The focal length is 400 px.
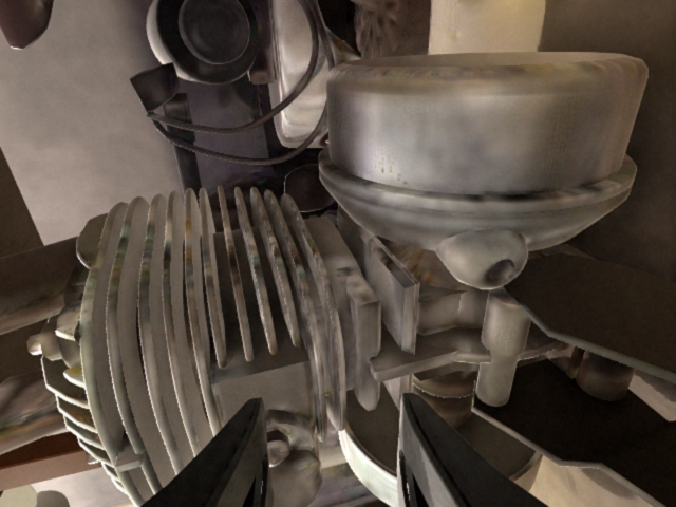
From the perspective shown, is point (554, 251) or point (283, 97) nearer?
point (554, 251)

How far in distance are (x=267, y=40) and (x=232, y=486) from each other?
64.0cm

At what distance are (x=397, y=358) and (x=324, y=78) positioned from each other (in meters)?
0.493

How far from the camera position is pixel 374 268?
0.596 ft

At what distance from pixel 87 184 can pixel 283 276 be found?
36.57 inches

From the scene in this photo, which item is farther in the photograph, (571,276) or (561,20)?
(561,20)

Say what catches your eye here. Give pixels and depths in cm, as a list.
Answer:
- dark grey cable (302, 3): 48.5 cm

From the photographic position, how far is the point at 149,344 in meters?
0.125

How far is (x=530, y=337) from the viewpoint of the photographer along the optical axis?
17.0 cm

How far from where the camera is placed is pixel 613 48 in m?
0.178

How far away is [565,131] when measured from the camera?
12.2cm

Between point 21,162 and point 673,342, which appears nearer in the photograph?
point 673,342

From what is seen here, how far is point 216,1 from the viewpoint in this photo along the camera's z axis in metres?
0.513

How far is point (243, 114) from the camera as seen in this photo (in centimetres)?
90.7

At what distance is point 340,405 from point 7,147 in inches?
38.71

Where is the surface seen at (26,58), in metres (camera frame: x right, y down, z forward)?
(-0.596, -0.373, 0.764)

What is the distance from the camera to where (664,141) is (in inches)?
6.33

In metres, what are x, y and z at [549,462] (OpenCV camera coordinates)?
(0.138, 0.136, 0.260)
